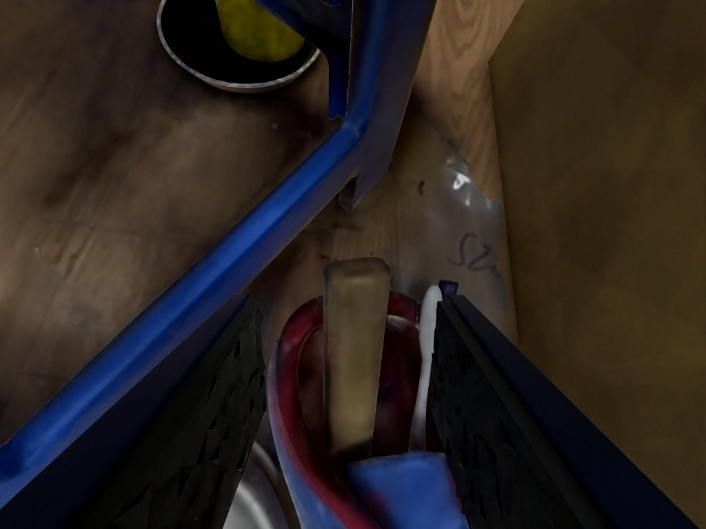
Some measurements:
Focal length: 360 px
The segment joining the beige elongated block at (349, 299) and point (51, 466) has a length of 8.3 cm.
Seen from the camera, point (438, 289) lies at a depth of 12.8 cm.
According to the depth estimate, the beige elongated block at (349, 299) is 11.0 cm from the camera.
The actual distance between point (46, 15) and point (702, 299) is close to 39.0 cm.
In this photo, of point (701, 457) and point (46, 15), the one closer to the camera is point (701, 457).
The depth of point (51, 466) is 3.1 cm.
